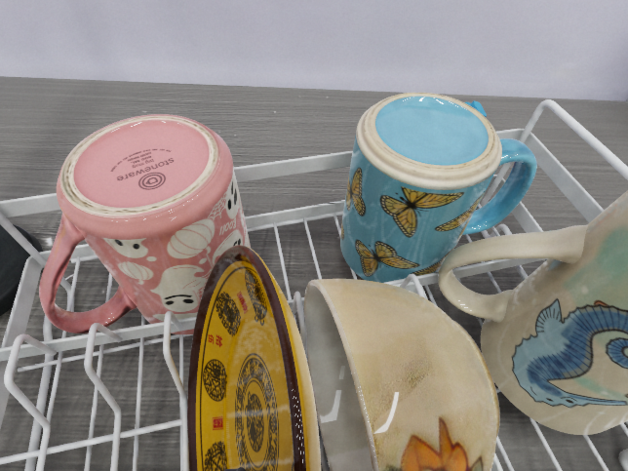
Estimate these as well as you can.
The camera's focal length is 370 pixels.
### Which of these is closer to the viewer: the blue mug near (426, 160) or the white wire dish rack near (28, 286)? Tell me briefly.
The blue mug is nearer the lens.

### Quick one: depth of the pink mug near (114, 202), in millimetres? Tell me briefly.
Looks like 172 mm.

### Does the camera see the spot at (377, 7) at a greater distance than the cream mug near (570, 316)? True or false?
True

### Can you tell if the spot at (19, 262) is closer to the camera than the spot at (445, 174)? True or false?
False

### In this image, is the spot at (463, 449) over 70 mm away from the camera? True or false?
True

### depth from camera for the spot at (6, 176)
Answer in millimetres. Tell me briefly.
Estimated at 407 mm.

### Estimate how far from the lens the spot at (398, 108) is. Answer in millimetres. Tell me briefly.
Close to 230 mm.

